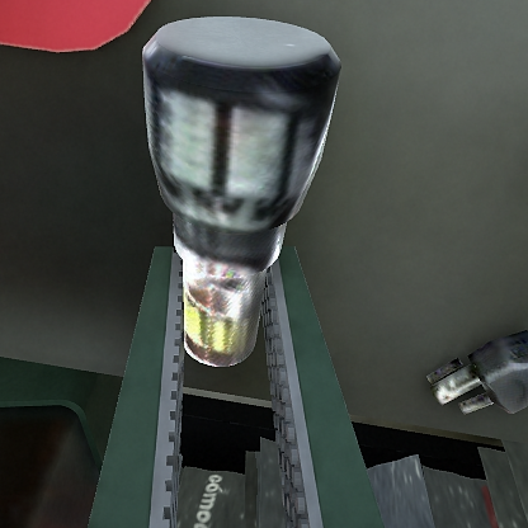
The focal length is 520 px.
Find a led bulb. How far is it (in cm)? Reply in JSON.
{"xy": [272, 95], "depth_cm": 8.4}
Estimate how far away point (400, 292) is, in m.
0.178
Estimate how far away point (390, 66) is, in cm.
14.6
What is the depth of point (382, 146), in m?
0.157
